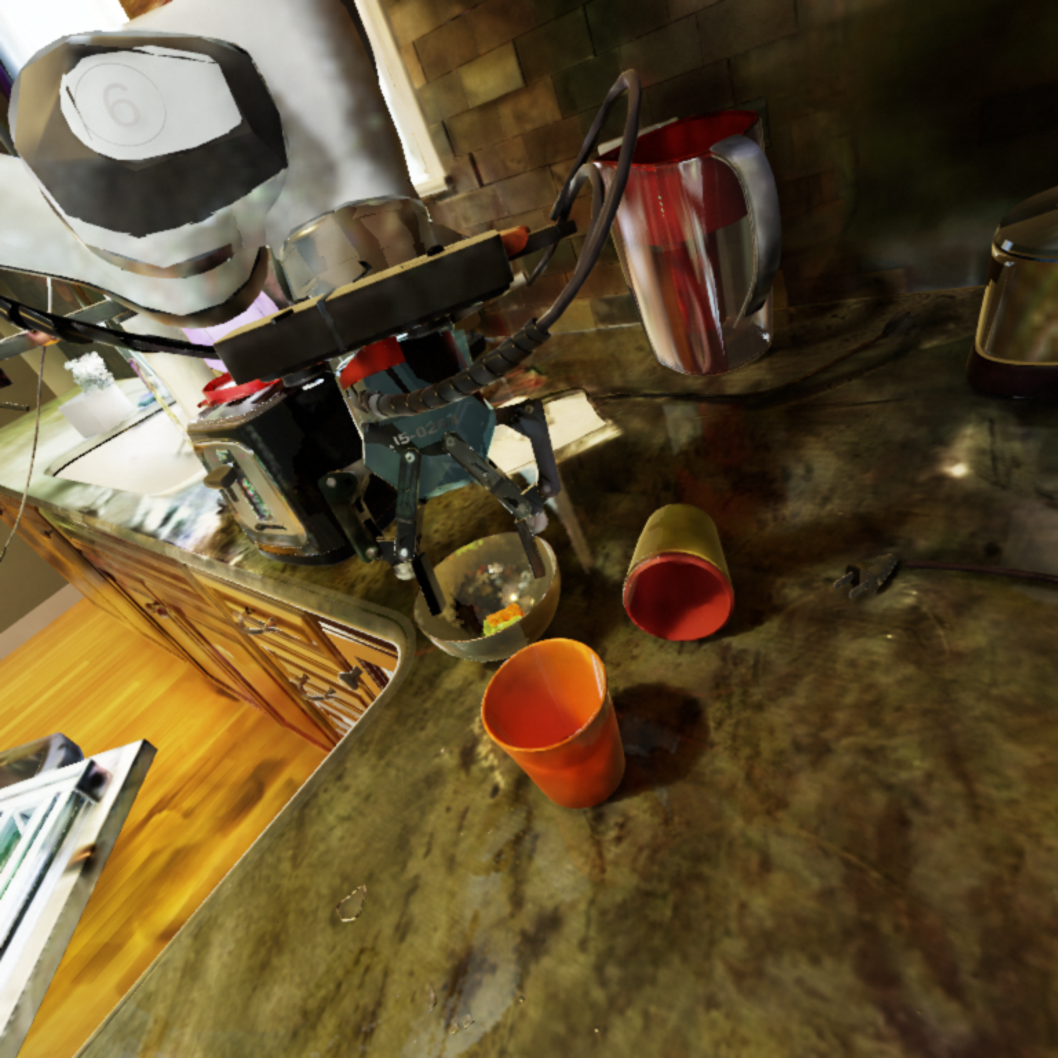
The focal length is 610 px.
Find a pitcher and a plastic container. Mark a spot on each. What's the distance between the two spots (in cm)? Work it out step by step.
Pitcher: pixel (701, 166), depth ~ 58.7 cm
Plastic container: pixel (573, 768), depth ~ 33.7 cm
Gap in the image plane ~ 49.9 cm
Depth gap = 58.7 - 33.7 = 25.0 cm
Distance = sqrt(gap in the image plane**2 + depth gap**2) = sqrt(49.9**2 + 25.0**2) = 55.8 cm
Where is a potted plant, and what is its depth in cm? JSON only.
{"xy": [104, 407], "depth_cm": 165.6}
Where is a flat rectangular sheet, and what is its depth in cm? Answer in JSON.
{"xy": [580, 422], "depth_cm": 76.0}
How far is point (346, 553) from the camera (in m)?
0.692
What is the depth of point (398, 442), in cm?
35.9
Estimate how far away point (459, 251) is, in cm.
25.5
